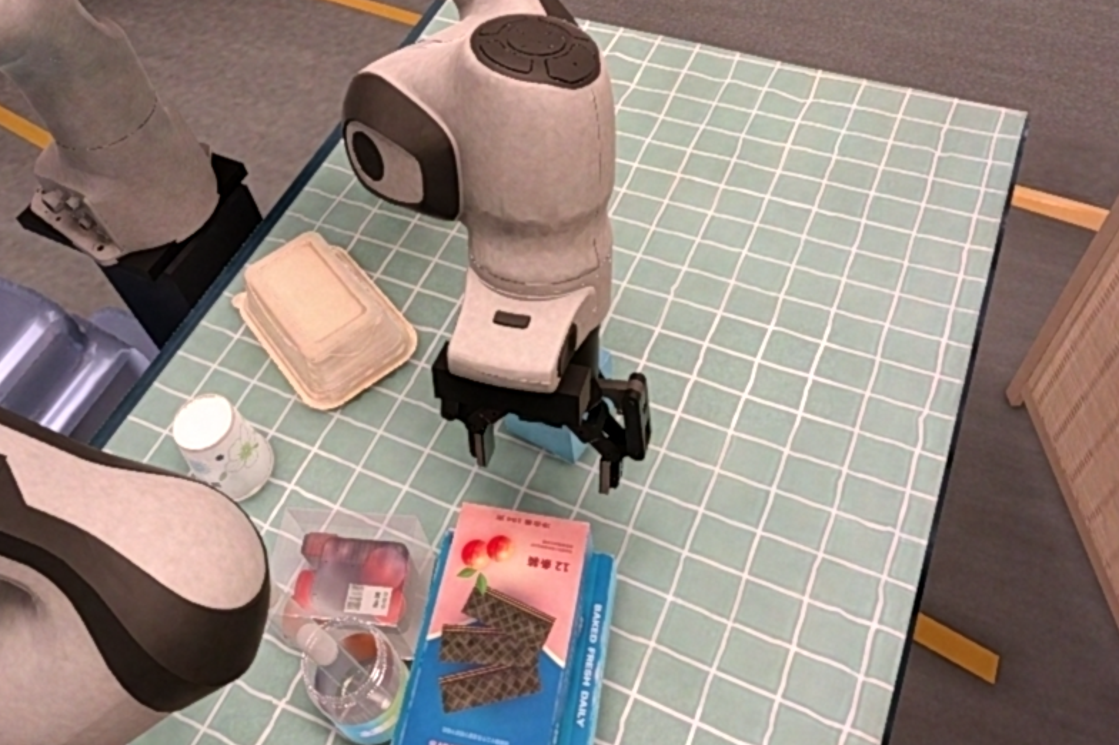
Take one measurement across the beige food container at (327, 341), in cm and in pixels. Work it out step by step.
Actual span ≈ 11.2 cm
Opposite edges: (274, 349), (365, 281)
Span in pixels = √((365 − 274)² + (349 − 281)²) = 114 px
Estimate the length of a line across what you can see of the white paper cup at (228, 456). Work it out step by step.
Actual span ≈ 10.2 cm
Opposite edges: (181, 407), (259, 489)
Span in pixels = √((259 − 181)² + (489 − 407)²) = 113 px
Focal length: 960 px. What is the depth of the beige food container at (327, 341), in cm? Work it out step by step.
Distance from the camera = focal length × actual span ÷ span in pixels = 960 × 11.2 ÷ 114 = 94.3 cm
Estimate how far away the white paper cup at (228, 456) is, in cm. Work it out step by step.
Distance from the camera = focal length × actual span ÷ span in pixels = 960 × 10.2 ÷ 113 = 86.7 cm
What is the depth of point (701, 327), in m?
0.900
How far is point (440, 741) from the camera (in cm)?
61.4
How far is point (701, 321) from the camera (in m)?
0.904
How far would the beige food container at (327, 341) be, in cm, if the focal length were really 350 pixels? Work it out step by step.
Distance from the camera = focal length × actual span ÷ span in pixels = 350 × 11.2 ÷ 114 = 34.4 cm
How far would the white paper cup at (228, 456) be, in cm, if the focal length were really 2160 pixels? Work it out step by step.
Distance from the camera = focal length × actual span ÷ span in pixels = 2160 × 10.2 ÷ 113 = 195.0 cm
